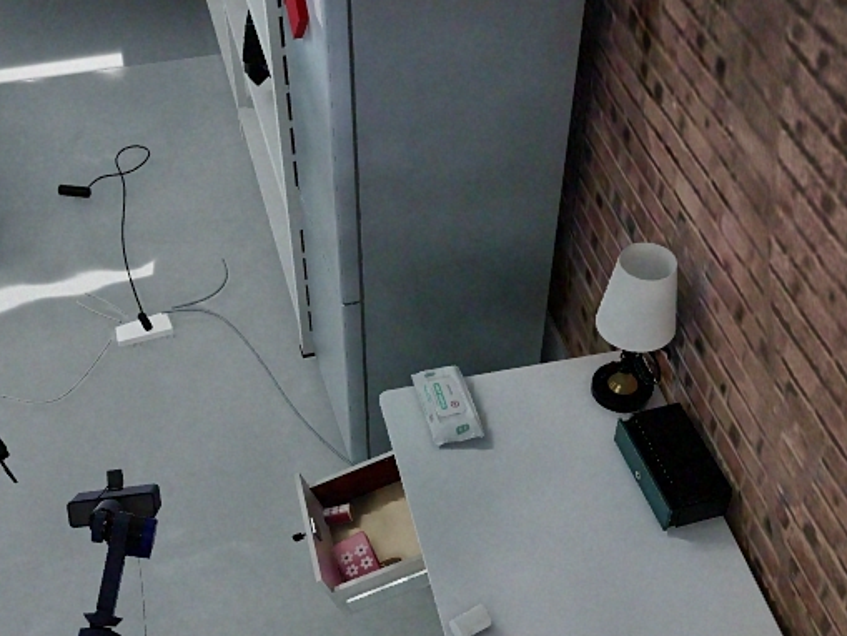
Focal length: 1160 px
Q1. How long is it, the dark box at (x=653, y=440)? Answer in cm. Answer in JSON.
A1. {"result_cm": 25}

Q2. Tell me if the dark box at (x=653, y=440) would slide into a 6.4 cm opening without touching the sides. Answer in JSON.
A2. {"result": false}

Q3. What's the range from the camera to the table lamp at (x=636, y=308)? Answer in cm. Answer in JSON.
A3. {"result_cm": 227}

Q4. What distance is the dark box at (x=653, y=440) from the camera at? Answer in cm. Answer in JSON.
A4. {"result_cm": 235}

